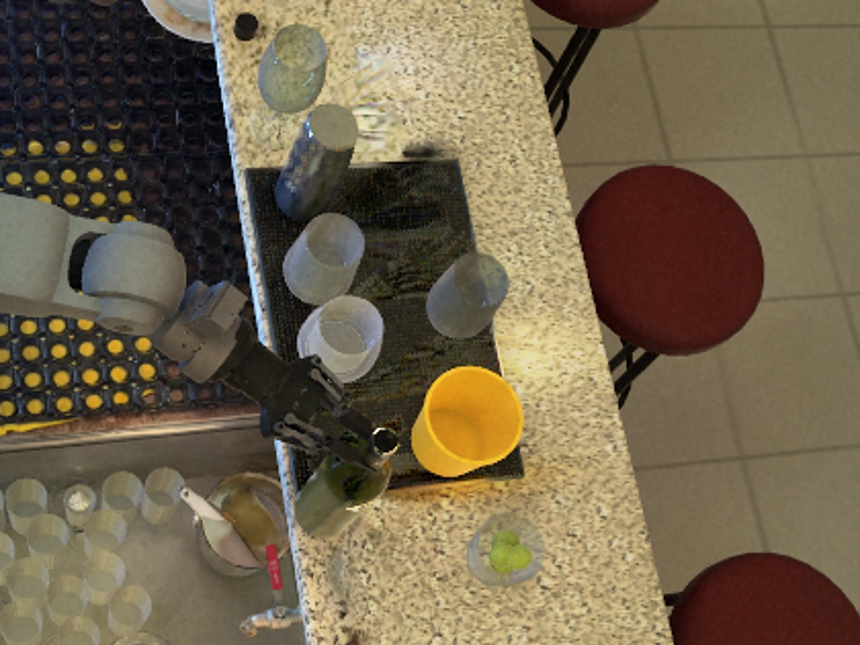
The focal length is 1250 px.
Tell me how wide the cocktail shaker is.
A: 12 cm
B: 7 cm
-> B
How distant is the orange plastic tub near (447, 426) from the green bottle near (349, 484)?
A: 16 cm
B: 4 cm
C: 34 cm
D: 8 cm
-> C
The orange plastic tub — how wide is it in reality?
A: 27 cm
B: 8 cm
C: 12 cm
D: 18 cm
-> C
